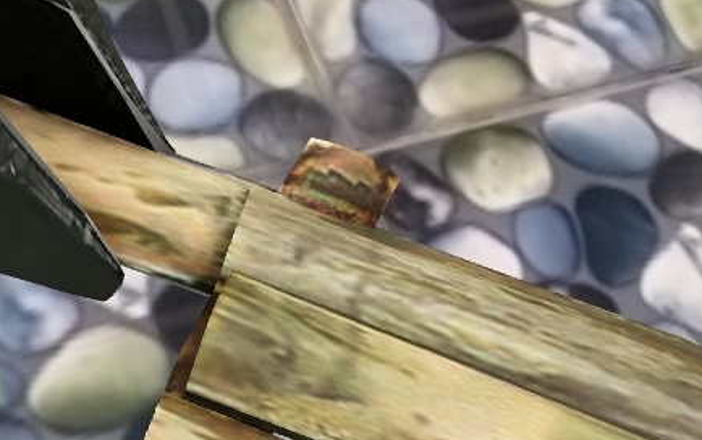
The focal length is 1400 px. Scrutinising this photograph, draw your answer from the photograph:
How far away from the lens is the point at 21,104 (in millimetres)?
327

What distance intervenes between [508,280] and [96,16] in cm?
11.4

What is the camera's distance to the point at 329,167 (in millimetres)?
338

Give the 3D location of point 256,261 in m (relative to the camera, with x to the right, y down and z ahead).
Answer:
(-0.021, 0.009, 0.314)

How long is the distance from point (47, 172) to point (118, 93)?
0.033 m

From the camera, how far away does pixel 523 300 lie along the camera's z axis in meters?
0.328

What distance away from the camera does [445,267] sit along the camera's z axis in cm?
32.8

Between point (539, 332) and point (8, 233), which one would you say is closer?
point (8, 233)

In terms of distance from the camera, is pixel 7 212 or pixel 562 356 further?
pixel 562 356

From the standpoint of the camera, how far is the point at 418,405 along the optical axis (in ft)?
0.981

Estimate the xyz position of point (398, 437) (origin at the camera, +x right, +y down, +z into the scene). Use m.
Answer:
(0.010, 0.046, 0.296)

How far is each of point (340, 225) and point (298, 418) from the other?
0.053 metres

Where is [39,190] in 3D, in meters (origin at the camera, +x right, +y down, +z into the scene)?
(-0.064, -0.006, 0.288)

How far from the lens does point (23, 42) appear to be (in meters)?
0.310

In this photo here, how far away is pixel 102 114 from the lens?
0.324 metres

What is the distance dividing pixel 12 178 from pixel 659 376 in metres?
0.152

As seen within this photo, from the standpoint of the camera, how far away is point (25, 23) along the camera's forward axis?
30.4 centimetres

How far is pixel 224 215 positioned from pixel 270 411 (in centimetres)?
5.1

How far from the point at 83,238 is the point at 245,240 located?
0.037m

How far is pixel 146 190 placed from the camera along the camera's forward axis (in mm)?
319
